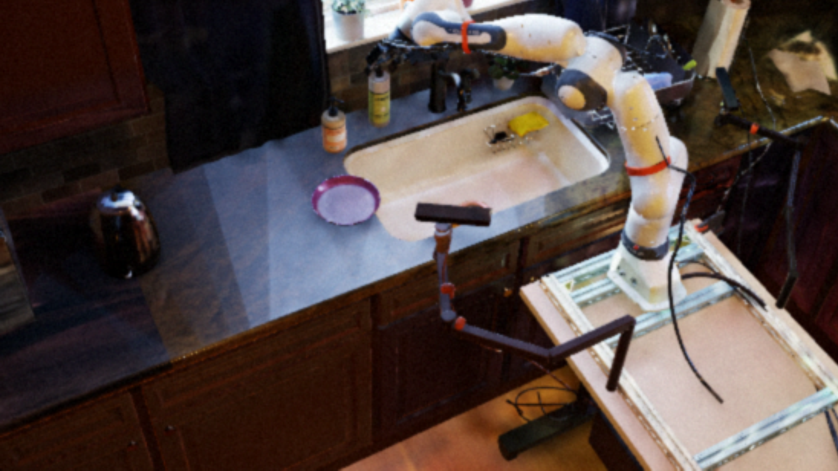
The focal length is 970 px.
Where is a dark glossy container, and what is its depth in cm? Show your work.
Pixel: (139, 240)
Endpoints: (92, 240), (155, 222)
Size in pixels = √((155 - 92)² + (240 - 222)²) = 66 px
Physical size ≈ 15.0 cm
Distance = focal length · physical size / size in pixels = 970 · 15.0 / 66 = 220.5 cm
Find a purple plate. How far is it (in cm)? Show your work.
Pixel: (354, 208)
Endpoints: (311, 201), (380, 201)
Size in pixels = 380 - 311 = 69 px
Physical size ≈ 18.6 cm
Distance = focal length · physical size / size in pixels = 970 · 18.6 / 69 = 261.5 cm
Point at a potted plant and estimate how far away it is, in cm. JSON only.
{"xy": [354, 14], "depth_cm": 266.1}
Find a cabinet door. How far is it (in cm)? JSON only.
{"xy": [431, 378], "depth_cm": 290.5}
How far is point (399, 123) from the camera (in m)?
2.903
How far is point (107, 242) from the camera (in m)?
2.307
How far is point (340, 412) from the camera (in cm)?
276.0
